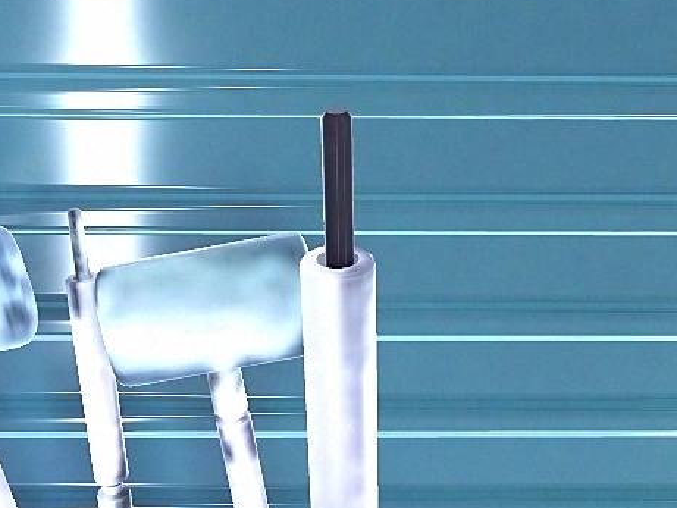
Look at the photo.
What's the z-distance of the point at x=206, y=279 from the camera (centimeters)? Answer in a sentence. The distance from the camera to the point at x=206, y=279 is 17.5 cm.
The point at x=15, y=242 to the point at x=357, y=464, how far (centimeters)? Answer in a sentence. Between the point at x=15, y=242 and the point at x=357, y=464, the distance is 10.5 cm.
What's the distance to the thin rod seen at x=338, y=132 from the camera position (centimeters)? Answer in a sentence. The thin rod seen at x=338, y=132 sits 8.2 cm from the camera.
